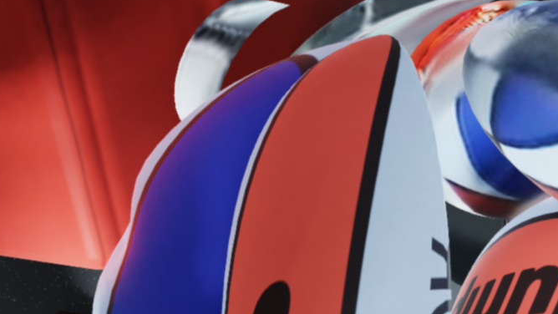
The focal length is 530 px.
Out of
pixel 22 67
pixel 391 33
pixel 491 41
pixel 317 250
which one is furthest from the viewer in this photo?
pixel 391 33

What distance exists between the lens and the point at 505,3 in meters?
0.330

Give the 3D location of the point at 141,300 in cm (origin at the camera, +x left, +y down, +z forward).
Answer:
(3.1, 3.2, 11.7)

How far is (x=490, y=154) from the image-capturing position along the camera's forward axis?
32.5 cm

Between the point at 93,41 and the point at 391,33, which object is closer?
the point at 93,41

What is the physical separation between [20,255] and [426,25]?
1.047ft

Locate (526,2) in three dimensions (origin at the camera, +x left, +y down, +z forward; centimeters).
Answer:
(-15.3, -9.5, 32.6)

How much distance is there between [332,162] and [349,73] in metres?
0.022

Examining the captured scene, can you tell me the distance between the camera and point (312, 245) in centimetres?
9.0

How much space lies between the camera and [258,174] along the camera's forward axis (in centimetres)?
9.7

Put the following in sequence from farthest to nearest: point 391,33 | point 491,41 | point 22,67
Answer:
point 391,33, point 491,41, point 22,67

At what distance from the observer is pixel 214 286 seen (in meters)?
0.102

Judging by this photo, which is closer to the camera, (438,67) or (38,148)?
(38,148)

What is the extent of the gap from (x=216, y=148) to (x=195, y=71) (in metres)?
0.094

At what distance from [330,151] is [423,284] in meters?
0.027

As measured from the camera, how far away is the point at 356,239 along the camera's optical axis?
90 mm

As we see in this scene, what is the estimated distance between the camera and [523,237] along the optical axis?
26.9cm

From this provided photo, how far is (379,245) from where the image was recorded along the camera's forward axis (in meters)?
0.090

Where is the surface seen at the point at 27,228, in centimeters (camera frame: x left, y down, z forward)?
(12.7, 3.6, 26.3)

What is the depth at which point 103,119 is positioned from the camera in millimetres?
244

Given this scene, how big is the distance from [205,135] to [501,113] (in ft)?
0.582

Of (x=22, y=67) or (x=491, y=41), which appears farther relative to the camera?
(x=491, y=41)

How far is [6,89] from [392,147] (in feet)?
0.677
